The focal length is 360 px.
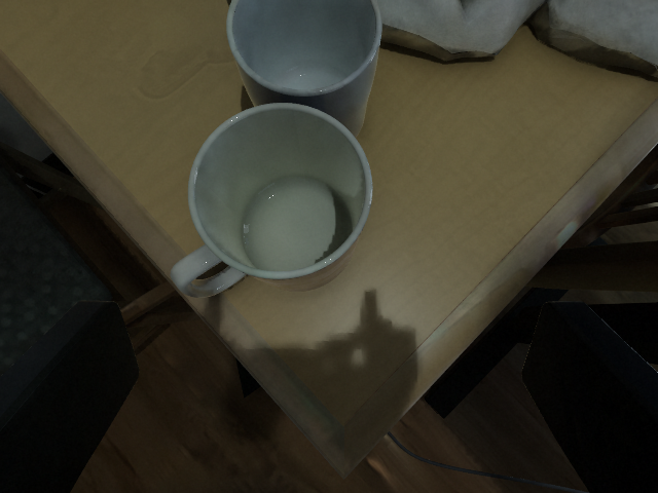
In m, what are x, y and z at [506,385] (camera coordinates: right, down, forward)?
(0.472, 0.371, 0.959)

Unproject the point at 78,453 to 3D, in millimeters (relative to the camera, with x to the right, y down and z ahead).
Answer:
(-43, 35, 61)

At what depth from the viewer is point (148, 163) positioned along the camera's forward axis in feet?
0.824

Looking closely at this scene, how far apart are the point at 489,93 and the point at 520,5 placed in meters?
0.054

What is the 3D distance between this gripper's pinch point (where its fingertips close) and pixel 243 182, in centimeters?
13.8

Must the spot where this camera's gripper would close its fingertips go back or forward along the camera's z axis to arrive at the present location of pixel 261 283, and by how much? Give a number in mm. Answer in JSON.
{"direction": "forward", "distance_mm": 147}

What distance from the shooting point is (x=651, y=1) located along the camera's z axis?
0.742 feet

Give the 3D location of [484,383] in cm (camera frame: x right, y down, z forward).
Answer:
(41.5, 36.6, 96.0)

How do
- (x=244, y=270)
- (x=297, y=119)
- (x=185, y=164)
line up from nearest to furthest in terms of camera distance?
1. (x=244, y=270)
2. (x=297, y=119)
3. (x=185, y=164)

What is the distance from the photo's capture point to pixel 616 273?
13.02 inches

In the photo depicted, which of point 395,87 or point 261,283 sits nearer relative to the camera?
point 261,283

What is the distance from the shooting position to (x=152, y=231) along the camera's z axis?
0.242 metres

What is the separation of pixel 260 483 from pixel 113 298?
0.645 m

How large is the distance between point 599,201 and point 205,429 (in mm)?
999

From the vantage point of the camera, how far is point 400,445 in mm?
925

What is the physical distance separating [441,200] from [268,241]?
0.394ft

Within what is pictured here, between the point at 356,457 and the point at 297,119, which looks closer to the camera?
the point at 297,119

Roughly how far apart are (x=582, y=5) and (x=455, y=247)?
179 millimetres

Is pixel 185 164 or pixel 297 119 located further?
pixel 185 164

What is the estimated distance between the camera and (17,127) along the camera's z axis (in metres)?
0.857

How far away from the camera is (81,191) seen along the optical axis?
90.3 cm

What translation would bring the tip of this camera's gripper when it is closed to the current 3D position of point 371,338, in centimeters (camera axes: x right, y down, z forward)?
(2.7, 4.5, 14.0)

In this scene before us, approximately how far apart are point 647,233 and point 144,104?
1303 millimetres

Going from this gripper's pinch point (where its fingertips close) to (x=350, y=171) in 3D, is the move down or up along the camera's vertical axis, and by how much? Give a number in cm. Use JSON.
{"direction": "up", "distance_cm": 5.2}

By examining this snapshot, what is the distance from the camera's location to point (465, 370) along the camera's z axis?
87.0 cm

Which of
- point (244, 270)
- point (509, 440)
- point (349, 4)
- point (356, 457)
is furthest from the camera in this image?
point (509, 440)

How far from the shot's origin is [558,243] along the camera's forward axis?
24.4 cm
